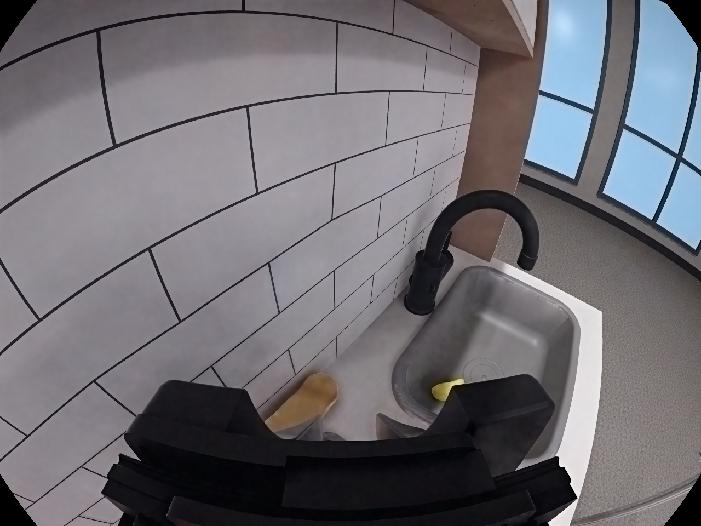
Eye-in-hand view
Give an estimate of the distance between the surface at (238,315) and the surface at (563,277). Answer: 1872 millimeters.
Between the surface at (495,377) and the surface at (563,277), which is nearer the lens? Answer: The surface at (495,377).
Q: distance between the surface at (189,457) and the surface at (311,408)? Answer: 181 millimeters.
Which sits further from the lens, the surface at (189,457) or the surface at (425,18)? Answer: The surface at (425,18).
Depth to the surface at (351,121), please. Answer: 137 millimeters.
Distance from camera: which is greater, the surface at (238,315) or the surface at (311,408)? Answer: The surface at (311,408).
